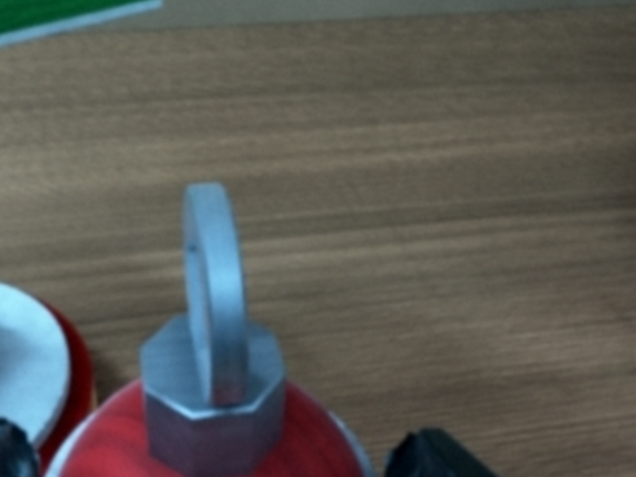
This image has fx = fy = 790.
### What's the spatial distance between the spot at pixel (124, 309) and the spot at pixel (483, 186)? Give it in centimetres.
Somewhere around 19.1 cm.

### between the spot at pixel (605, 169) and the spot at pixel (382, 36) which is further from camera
The spot at pixel (382, 36) lies farther out.

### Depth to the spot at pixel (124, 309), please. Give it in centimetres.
Close to 31.2 cm.

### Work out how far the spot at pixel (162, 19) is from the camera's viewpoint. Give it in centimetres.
About 52.9 cm from the camera.

